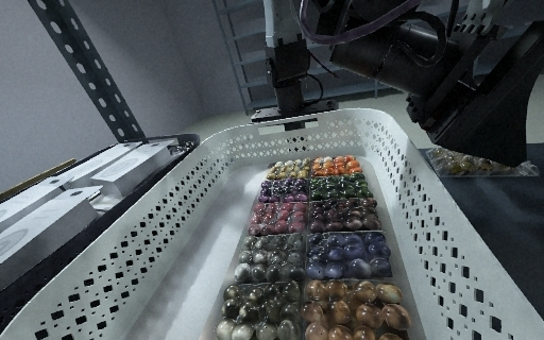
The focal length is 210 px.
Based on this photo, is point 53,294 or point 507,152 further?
point 507,152

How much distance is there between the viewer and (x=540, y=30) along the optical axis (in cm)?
14.5

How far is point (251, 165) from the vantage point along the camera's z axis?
0.37 metres

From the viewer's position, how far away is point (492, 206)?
19.7cm

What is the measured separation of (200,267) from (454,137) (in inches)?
10.51

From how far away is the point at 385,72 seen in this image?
0.22m

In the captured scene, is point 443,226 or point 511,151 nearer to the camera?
point 443,226

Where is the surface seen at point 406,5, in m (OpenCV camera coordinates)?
(0.078, -0.096, 0.124)

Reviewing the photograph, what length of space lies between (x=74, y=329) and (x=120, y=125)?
16.23 inches

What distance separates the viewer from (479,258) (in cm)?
10.2

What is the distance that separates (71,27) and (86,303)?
46.2 cm

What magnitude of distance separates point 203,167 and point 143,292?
16.6 centimetres

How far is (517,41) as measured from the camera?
16.0 cm

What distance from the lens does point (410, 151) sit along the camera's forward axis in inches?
7.46

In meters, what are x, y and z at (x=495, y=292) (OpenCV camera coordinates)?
(0.097, 0.053, 0.092)

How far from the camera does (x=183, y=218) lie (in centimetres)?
29.0
